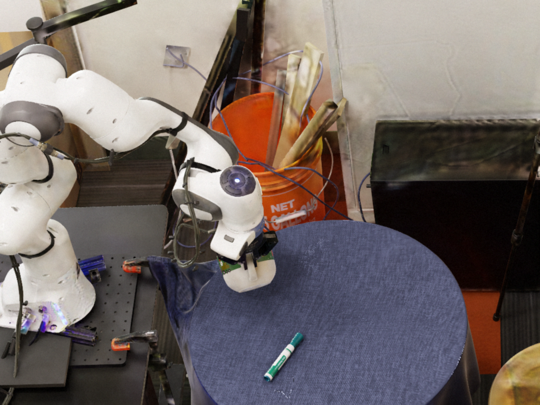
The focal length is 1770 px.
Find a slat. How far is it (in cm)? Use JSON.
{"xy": [270, 155], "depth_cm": 493.8}
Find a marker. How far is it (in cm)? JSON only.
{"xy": [289, 350], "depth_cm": 379.0}
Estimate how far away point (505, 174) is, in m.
4.432
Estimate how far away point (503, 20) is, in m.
4.334
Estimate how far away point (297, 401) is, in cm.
372.0
